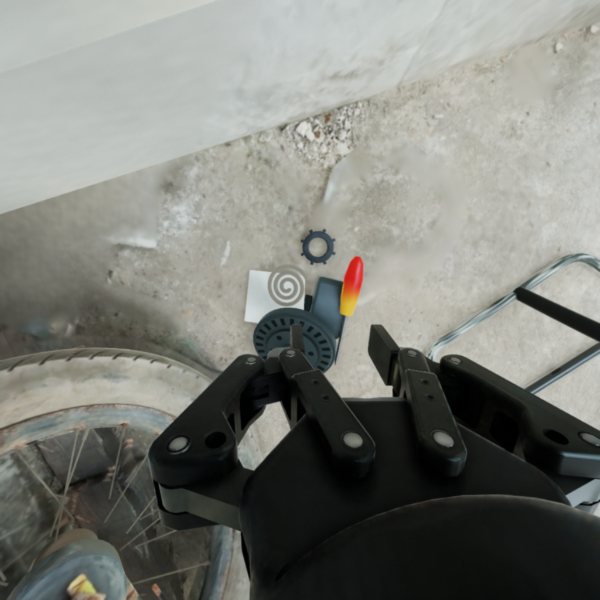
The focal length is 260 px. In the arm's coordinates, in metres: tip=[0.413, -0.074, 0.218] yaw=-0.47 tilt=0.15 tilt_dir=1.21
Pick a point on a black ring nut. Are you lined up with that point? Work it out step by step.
Black ring nut: pixel (330, 252)
Spot straight below the gripper: (314, 297)
Error right in the image ≈ 0.025 m
Error up in the image ≈ 0.061 m
Image right, in the arm's axes = (cos(yaw), sin(yaw)) = (cos(-0.47), sin(-0.47)) = (0.892, -0.453)
Image up, in the arm's axes = (-sin(yaw), cos(yaw)) = (0.453, 0.892)
Move = error right · image right + error up · image up = 0.025 · (0.892, -0.453) + 0.061 · (0.453, 0.892) = (0.050, 0.043) m
Target = tip + move = (0.413, -0.074) + (0.050, 0.043) = (0.463, -0.031) m
Distance to move = √(0.050² + 0.043²) = 0.066 m
Lined up (within 0.02 m)? 0.066 ≥ 0.02, so no
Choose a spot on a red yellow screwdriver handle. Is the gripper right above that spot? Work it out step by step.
Red yellow screwdriver handle: pixel (354, 272)
Spot straight below the gripper: (314, 297)
Error right in the image ≈ 0.047 m
Error up in the image ≈ 0.035 m
Image right, in the arm's axes = (cos(yaw), sin(yaw)) = (cos(-0.47), sin(-0.47)) = (0.892, -0.453)
Image up, in the arm's axes = (-sin(yaw), cos(yaw)) = (0.453, 0.892)
Move = error right · image right + error up · image up = 0.047 · (0.892, -0.453) + 0.035 · (0.453, 0.892) = (0.058, 0.010) m
Target = tip + move = (0.413, -0.074) + (0.058, 0.010) = (0.471, -0.064) m
Distance to move = √(0.058² + 0.010²) = 0.059 m
Lined up (within 0.02 m)? 0.059 ≥ 0.02, so no
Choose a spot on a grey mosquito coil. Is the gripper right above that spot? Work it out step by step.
Grey mosquito coil: pixel (299, 296)
Spot straight below the gripper: (314, 297)
Error right in the image ≈ -0.019 m
Error up in the image ≈ 0.000 m
Image right, in the arm's axes = (cos(yaw), sin(yaw)) = (cos(-0.47), sin(-0.47)) = (0.892, -0.453)
Image up, in the arm's axes = (-sin(yaw), cos(yaw)) = (0.453, 0.892)
Move = error right · image right + error up · image up = -0.019 · (0.892, -0.453) + 0.000 · (0.453, 0.892) = (-0.017, 0.009) m
Target = tip + move = (0.413, -0.074) + (-0.017, 0.009) = (0.396, -0.065) m
Distance to move = √((-0.017)² + 0.009²) = 0.019 m
Lined up (within 0.02 m)? 0.019 < 0.02, so yes
